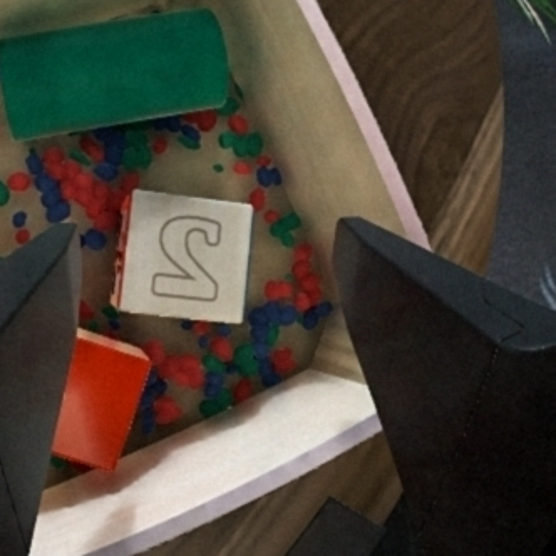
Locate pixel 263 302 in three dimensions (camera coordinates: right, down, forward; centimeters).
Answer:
(-0.4, 0.7, 18.3)

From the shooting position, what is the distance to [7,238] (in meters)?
0.159

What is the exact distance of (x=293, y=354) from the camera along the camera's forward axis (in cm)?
18.5

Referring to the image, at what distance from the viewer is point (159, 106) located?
0.154 m

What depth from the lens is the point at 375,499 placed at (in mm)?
201

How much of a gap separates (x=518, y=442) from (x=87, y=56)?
0.128 metres

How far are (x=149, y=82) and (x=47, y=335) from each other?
0.284 feet

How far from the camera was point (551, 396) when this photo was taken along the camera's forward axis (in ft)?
0.193

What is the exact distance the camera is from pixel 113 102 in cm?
14.7

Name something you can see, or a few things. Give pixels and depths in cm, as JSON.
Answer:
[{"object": "green block", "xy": [124, 81], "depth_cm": 14.4}, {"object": "loose beads", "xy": [262, 367], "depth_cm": 17.9}]

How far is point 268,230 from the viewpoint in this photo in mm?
183

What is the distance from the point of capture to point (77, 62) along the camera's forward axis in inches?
5.46

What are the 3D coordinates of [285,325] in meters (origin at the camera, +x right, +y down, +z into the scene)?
(0.002, 0.014, 0.182)
